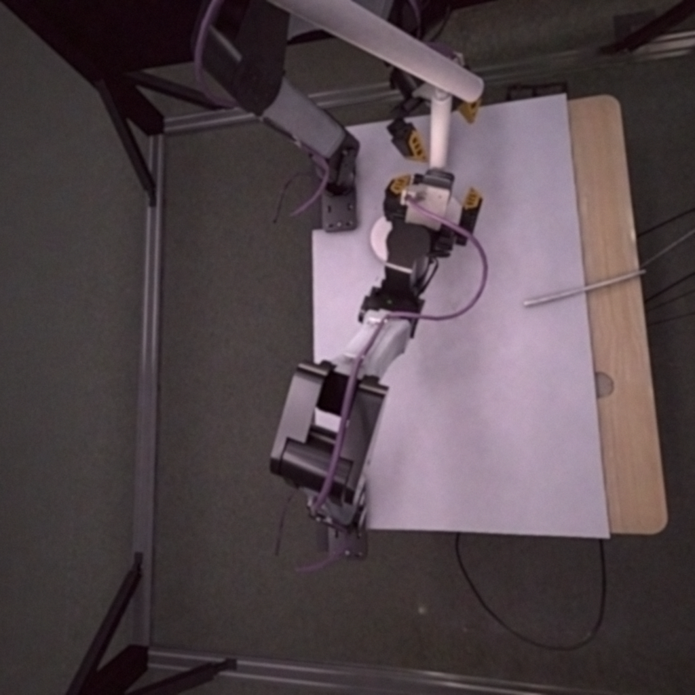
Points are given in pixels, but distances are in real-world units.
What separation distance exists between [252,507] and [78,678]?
66.9 centimetres

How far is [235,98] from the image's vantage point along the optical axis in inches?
18.39

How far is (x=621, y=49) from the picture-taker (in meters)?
1.35

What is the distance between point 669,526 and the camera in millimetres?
1206

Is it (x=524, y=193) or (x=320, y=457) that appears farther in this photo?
(x=524, y=193)

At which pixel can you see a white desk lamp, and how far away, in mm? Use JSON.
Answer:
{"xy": [459, 80], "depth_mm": 424}

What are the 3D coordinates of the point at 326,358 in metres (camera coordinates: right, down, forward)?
(-0.040, 0.021, 0.802)

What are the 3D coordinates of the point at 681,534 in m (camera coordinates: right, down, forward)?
(0.975, 0.545, 1.198)

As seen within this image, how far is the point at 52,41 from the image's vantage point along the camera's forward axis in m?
1.24

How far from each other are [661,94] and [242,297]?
157.5 cm

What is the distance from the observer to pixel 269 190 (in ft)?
5.19

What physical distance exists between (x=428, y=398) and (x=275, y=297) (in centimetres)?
91.8

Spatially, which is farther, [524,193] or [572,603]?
[572,603]

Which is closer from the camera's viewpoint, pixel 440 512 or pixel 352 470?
pixel 352 470

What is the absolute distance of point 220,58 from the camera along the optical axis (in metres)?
0.45

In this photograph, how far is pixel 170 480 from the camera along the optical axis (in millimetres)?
1526

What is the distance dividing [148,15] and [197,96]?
365 mm

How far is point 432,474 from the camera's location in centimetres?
74.2
